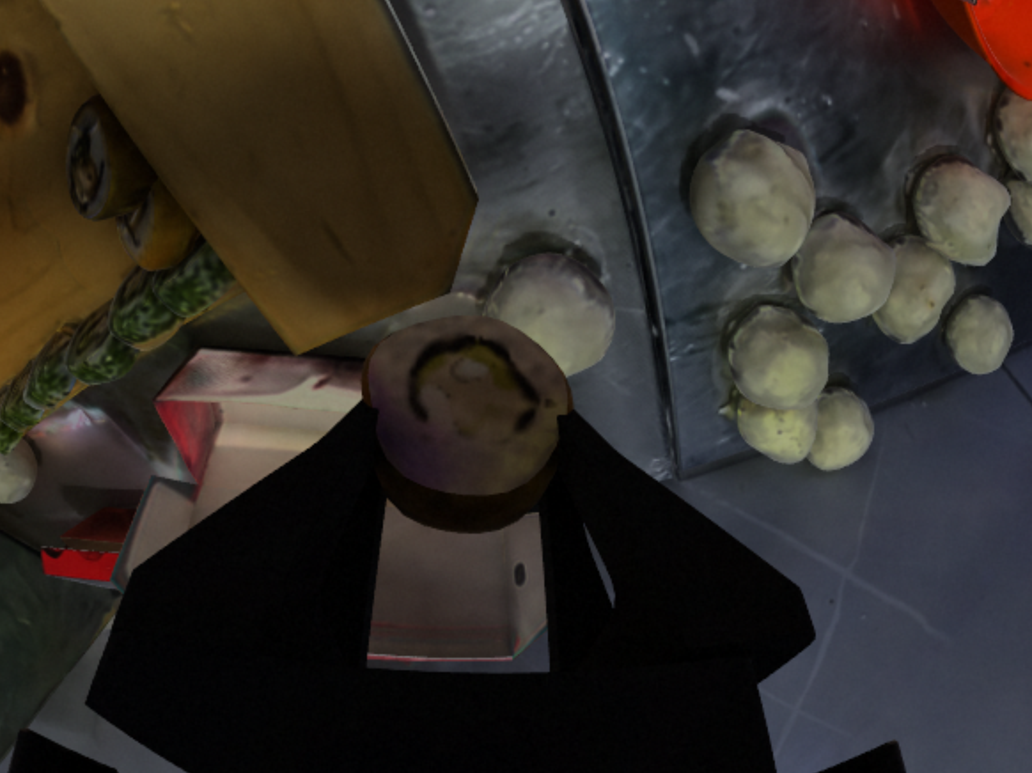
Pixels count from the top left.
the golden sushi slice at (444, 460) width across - 4.0 centimetres
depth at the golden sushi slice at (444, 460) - 9.5 centimetres
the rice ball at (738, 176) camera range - 18.9 centimetres
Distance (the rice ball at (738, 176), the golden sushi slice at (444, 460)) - 19.4 centimetres
